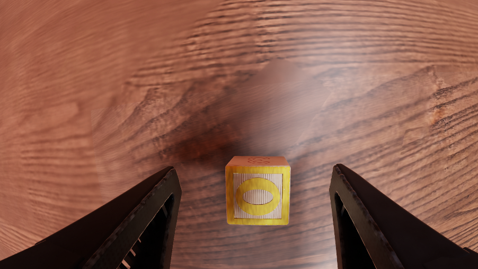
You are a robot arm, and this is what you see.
- Advance the TCP 0.035 metres along its approach direction: would it remain short of the spot at pixel (x=103, y=119)?
- Yes
- Advance the TCP 0.09 metres along its approach direction: would it remain short of the spot at pixel (x=304, y=74)?
- No
- Advance the TCP 0.026 metres along its approach direction: would it remain short of the spot at pixel (x=286, y=244)?
- No
- How should I move — left/right, up/down — so the gripper aims at the spot at pixel (x=103, y=119)? Use a full sentence.
- Pointing the fingers straight at the spot at pixel (x=103, y=119) calls for a shift of 0.108 metres left and 0.002 metres up.
